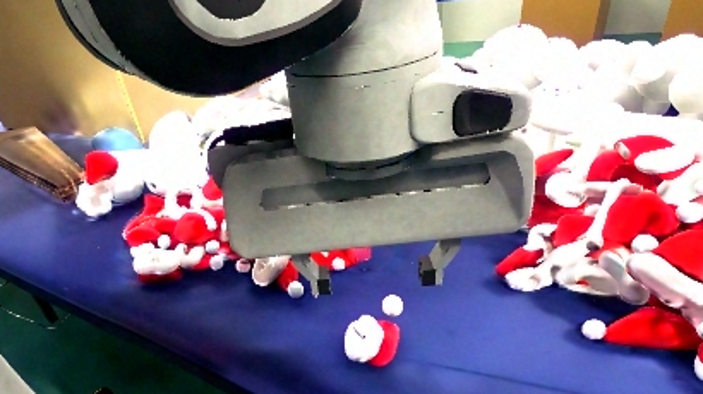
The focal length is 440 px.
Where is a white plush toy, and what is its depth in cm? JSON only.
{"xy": [139, 167], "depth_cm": 71.5}
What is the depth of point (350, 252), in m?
0.458
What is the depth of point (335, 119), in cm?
22.9
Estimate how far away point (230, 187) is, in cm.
28.0
